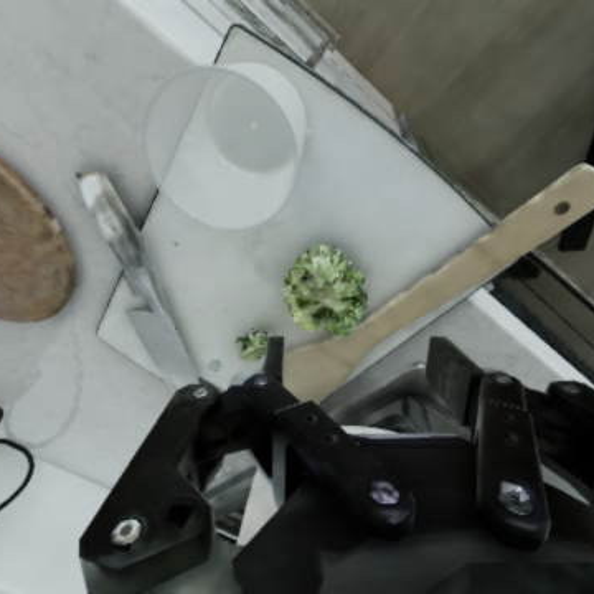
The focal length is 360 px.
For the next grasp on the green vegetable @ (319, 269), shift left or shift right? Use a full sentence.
With the gripper as reference, the green vegetable @ (319, 269) sits to the left.
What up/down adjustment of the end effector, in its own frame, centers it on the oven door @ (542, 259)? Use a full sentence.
The gripper's vertical error to the oven door @ (542, 259), expressed in its own frame, is 2.6 cm down.
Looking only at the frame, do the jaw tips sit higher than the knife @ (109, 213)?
No.
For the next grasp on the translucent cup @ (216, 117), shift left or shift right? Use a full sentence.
With the gripper as reference, the translucent cup @ (216, 117) sits to the left.
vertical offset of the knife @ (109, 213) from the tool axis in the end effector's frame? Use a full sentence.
The up/down offset of the knife @ (109, 213) from the tool axis, in the gripper's frame, is 5.5 cm up.
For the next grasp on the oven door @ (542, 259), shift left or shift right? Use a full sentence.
With the gripper as reference, the oven door @ (542, 259) sits to the right.
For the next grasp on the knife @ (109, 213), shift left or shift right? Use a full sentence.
With the gripper as reference, the knife @ (109, 213) sits to the left.
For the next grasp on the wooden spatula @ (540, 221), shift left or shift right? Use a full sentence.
With the gripper as reference, the wooden spatula @ (540, 221) sits to the right.
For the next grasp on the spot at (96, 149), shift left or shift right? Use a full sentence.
With the gripper as reference, the spot at (96, 149) sits to the left.
